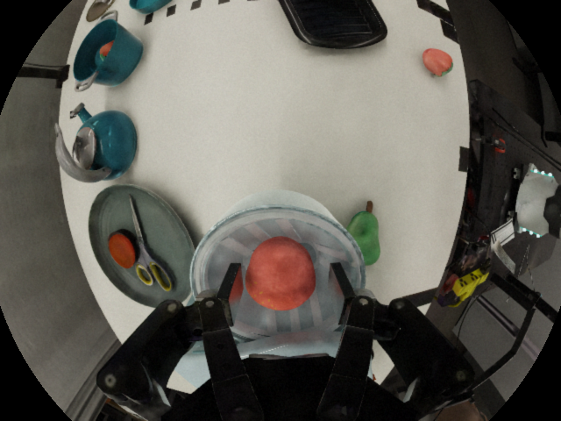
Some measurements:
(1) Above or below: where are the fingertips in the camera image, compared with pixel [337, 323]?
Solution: Above
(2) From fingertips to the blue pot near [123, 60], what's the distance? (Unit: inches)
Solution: 15.0
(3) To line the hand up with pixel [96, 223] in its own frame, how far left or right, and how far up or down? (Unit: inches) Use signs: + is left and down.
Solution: +14.5, +1.1
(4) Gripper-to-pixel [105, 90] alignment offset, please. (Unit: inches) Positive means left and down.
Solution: +13.2, -9.0
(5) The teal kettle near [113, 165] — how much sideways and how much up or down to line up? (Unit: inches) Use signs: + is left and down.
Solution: +10.5, -3.1
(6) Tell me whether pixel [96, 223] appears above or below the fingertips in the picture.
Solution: Above
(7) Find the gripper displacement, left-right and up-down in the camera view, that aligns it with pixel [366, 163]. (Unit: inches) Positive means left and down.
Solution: -5.1, -2.6
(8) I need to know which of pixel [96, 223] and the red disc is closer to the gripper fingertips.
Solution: red disc
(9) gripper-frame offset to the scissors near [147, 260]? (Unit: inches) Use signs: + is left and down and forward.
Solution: +9.7, +3.9, +6.1
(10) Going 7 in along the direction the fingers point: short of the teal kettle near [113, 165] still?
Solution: No
